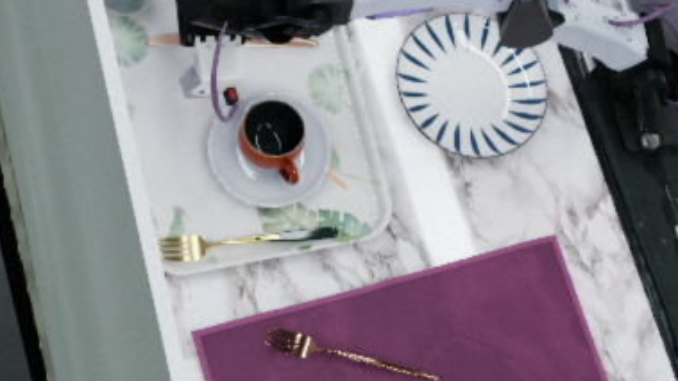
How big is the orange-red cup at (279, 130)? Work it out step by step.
True size ~ 8.8 cm
Edge pixels: (259, 169), (293, 105)
Size in the image = sqrt((293 - 259)**2 + (169 - 105)**2) = 72 px
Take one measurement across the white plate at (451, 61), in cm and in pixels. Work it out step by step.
True size ~ 20.9 cm
Edge pixels: (407, 36), (532, 135)
Size in the image = sqrt((532 - 407)**2 + (135 - 36)**2) = 159 px
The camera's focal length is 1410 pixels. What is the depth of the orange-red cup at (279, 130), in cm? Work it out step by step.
Distance = focal length * true size / size in the image = 1410 * 8.8 / 72 = 172.3 cm
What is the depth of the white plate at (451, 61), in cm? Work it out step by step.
Distance = focal length * true size / size in the image = 1410 * 20.9 / 159 = 185.3 cm
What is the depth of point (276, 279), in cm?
170.1
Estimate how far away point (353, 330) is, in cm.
170.4
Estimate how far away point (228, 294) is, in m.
1.678
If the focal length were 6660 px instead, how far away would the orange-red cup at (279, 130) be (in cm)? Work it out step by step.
Distance = focal length * true size / size in the image = 6660 * 8.8 / 72 = 814.0 cm
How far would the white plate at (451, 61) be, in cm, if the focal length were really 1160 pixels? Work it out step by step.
Distance = focal length * true size / size in the image = 1160 * 20.9 / 159 = 152.5 cm
